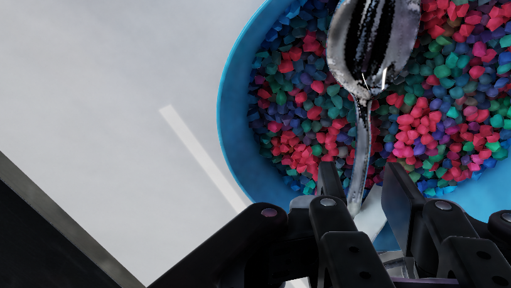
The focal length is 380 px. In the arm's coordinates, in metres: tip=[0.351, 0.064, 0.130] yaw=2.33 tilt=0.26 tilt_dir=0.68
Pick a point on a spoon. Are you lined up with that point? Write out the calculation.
Spoon: pixel (360, 22)
Where the gripper would land: (343, 114)
Offset right in the picture ~ 0.001 m
Offset up in the picture ~ 0.054 m
Picture right, in the arm's axes = (cos(yaw), sin(yaw)) = (cos(2.33), sin(2.33)) = (-0.688, 0.725)
Picture up, in the arm's axes = (-sin(yaw), cos(yaw)) = (-0.725, -0.688)
Move = offset right * picture right + offset up * picture up = 0.001 * (-0.688, 0.725) + 0.054 * (-0.725, -0.688) = (-0.040, -0.036) m
Goal = tip + move = (0.351, 0.064) + (-0.040, -0.036) = (0.311, 0.028) m
Distance to move = sqrt((-0.040)**2 + (-0.036)**2) = 0.054 m
Lined up (within 0.02 m)? 0.054 >= 0.02, so no
